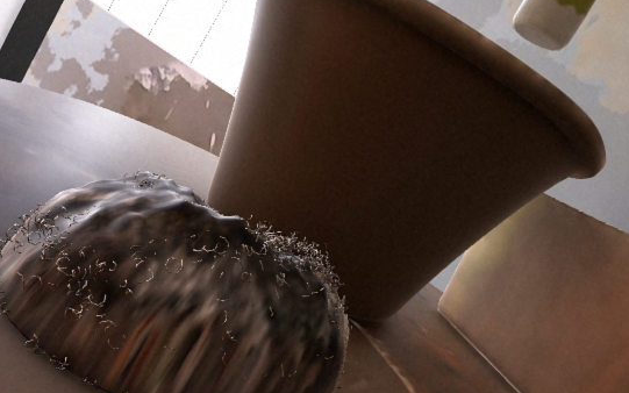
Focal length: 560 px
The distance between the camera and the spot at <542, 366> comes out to 15 inches.
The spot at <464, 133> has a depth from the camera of 11 inches.
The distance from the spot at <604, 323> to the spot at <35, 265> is 13 inches.
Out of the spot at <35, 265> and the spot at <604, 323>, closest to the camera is the spot at <35, 265>.
